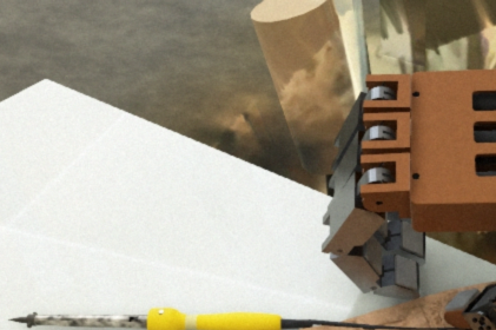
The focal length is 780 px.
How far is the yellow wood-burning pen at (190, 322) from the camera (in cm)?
63.8
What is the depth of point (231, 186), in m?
0.781
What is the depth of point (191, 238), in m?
0.724
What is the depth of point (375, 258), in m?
0.602
